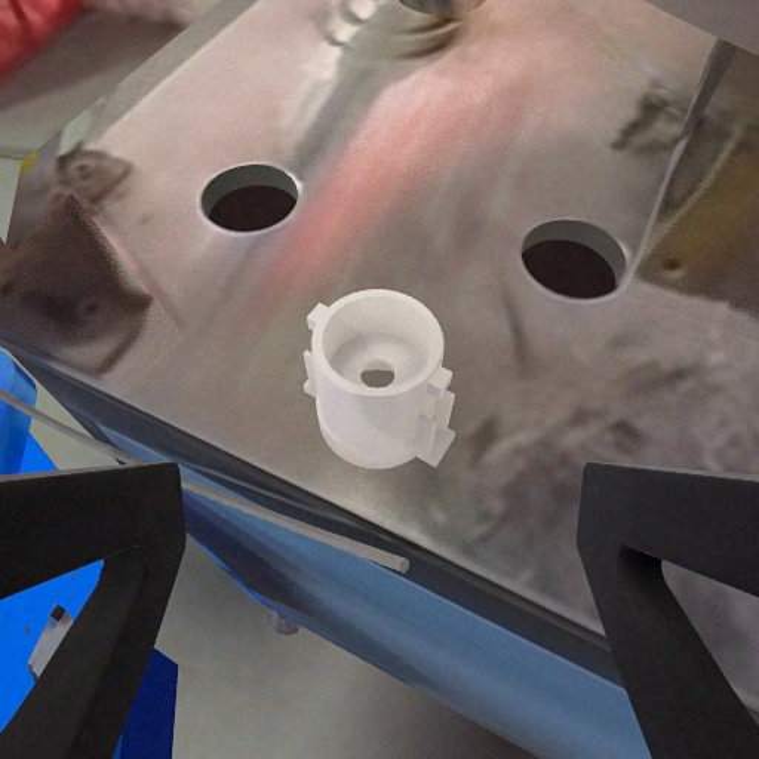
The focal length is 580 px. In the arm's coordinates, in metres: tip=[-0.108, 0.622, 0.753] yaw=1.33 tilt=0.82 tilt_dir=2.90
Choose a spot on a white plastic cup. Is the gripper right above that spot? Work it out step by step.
White plastic cup: pixel (386, 335)
Where the gripper would land: (378, 697)
Gap right in the image: about 0.001 m
Gap up in the image: about 0.070 m
Image right, in the arm's axes = (cos(yaw), sin(yaw)) = (cos(1.33), sin(1.33)) = (0.238, 0.971)
Image up, in the arm's axes = (-sin(yaw), cos(yaw)) = (-0.971, 0.238)
Move = gap right * image right + gap up * image up = 0.001 * (0.238, 0.971) + 0.070 * (-0.971, 0.238) = (-0.068, 0.018) m
Target = tip + move = (-0.108, 0.622) + (-0.068, 0.018) = (-0.176, 0.640) m
Length of the move = sqrt((-0.068)^2 + 0.018^2) = 0.070 m
Lined up (within 0.02 m)? 0.070 >= 0.02, so no
